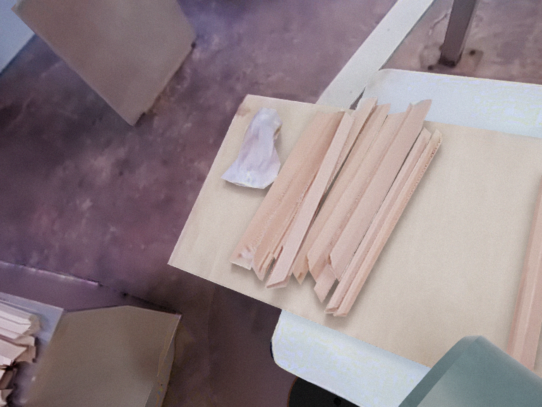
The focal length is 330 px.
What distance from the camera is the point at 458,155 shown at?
47.1cm

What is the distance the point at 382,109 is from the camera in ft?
1.69

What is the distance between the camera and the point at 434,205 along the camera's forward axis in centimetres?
45.2

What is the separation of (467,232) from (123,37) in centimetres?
116.3

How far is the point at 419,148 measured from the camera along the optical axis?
18.50 inches

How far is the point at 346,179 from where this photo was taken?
48.4 cm

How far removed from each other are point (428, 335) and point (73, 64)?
45.47 inches

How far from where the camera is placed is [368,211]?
43.8 cm

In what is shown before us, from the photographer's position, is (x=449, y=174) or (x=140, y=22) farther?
(x=140, y=22)

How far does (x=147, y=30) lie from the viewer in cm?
116.2

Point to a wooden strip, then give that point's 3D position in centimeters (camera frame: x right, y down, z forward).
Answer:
[286, 258], at (2.0, 7.2, 43.9)

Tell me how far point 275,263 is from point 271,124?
0.740ft

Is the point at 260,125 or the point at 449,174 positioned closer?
the point at 449,174

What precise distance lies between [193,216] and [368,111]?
32.5 centimetres

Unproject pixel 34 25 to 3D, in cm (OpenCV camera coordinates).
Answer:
(-63.5, -47.6, 89.0)

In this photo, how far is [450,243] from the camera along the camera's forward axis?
0.43m

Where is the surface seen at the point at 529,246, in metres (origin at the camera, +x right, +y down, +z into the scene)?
(0.309, 0.052, 0.397)

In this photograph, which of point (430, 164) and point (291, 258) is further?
point (430, 164)
